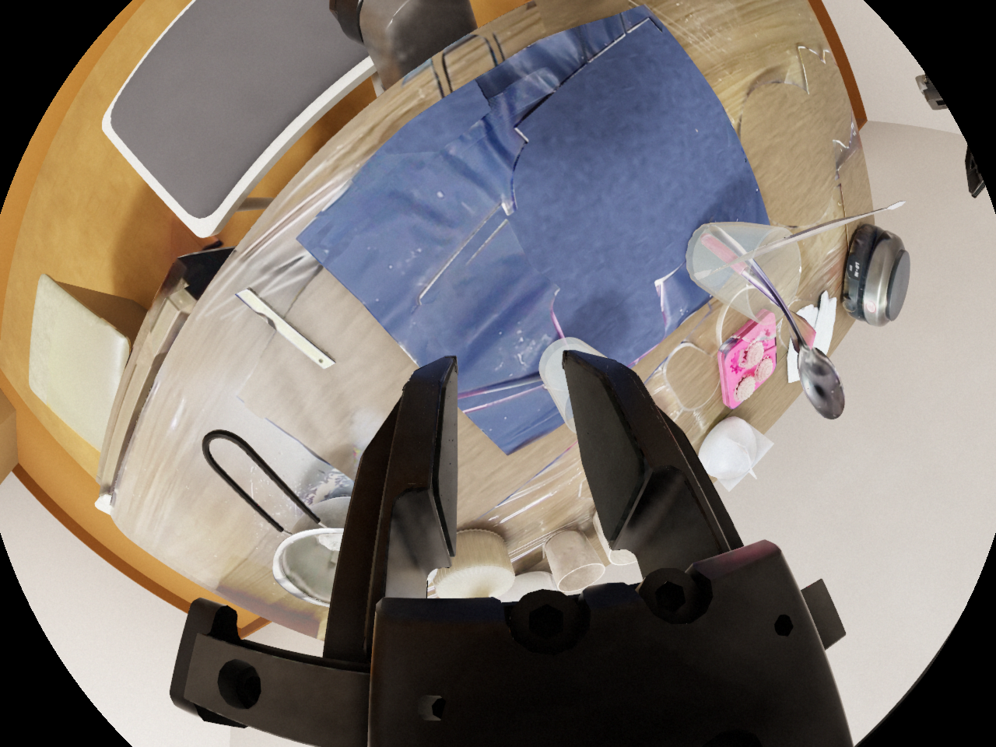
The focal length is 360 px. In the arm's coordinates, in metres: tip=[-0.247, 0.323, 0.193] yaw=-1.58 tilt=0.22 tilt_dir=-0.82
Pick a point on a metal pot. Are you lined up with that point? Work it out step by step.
Metal pot: at (303, 561)
Spot straight below the gripper: (453, 270)
Gap right in the image ≈ -0.170 m
Gap up in the image ≈ -0.231 m
Image right, in the arm's axes = (cos(yaw), sin(yaw)) = (cos(-1.58), sin(-1.58)) = (-0.009, -1.000)
Image up, in the arm's axes = (-sin(yaw), cos(yaw)) = (1.000, -0.009)
Move = gap right × image right + gap up × image up = -0.170 × (-0.009, -1.000) + (-0.231) × (1.000, -0.009) = (-0.229, 0.172) m
New position = tip + move = (-0.247, 0.323) + (-0.229, 0.172) = (-0.476, 0.495) m
Distance to move = √((-0.229)² + 0.172²) = 0.286 m
Lined up (within 0.02 m)? 0.286 ≥ 0.02, so no
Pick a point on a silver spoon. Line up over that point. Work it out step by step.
Silver spoon: at (818, 371)
Spot straight below the gripper: (453, 270)
Gap right in the image ≈ 0.242 m
Gap up in the image ≈ -0.050 m
Image right, in the arm's axes = (cos(yaw), sin(yaw)) = (cos(-1.58), sin(-1.58)) = (-0.009, -1.000)
Image up, in the arm's axes = (-sin(yaw), cos(yaw)) = (1.000, -0.009)
Move = gap right × image right + gap up × image up = 0.242 × (-0.009, -1.000) + (-0.050) × (1.000, -0.009) = (-0.052, -0.242) m
New position = tip + move = (-0.247, 0.323) + (-0.052, -0.242) = (-0.299, 0.081) m
Distance to move = √((-0.052)² + (-0.242)²) = 0.248 m
Lined up before moving (within 0.02 m)? 0.248 ≥ 0.02, so no
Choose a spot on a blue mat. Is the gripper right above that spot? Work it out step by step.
Blue mat: at (527, 245)
Spot straight below the gripper: (453, 270)
Gap right in the image ≈ 0.049 m
Gap up in the image ≈ 0.013 m
Image right, in the arm's axes = (cos(yaw), sin(yaw)) = (cos(-1.58), sin(-1.58)) = (-0.009, -1.000)
Image up, in the arm's axes = (-sin(yaw), cos(yaw)) = (1.000, -0.009)
Move = gap right × image right + gap up × image up = 0.049 × (-0.009, -1.000) + 0.013 × (1.000, -0.009) = (0.013, -0.049) m
New position = tip + move = (-0.247, 0.323) + (0.013, -0.049) = (-0.234, 0.274) m
Distance to move = √(0.013² + (-0.049)²) = 0.051 m
Lined up (within 0.02 m)? 0.051 ≥ 0.02, so no
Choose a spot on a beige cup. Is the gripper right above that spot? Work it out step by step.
Beige cup: at (566, 548)
Spot straight below the gripper: (453, 270)
Gap right in the image ≈ 0.092 m
Gap up in the image ≈ -0.285 m
Image right, in the arm's axes = (cos(yaw), sin(yaw)) = (cos(-1.58), sin(-1.58)) = (-0.009, -1.000)
Image up, in the arm's axes = (-sin(yaw), cos(yaw)) = (1.000, -0.009)
Move = gap right × image right + gap up × image up = 0.092 × (-0.009, -1.000) + (-0.285) × (1.000, -0.009) = (-0.286, -0.089) m
New position = tip + move = (-0.247, 0.323) + (-0.286, -0.089) = (-0.533, 0.234) m
Distance to move = √((-0.286)² + (-0.089)²) = 0.300 m
Lined up (within 0.02 m)? 0.300 ≥ 0.02, so no
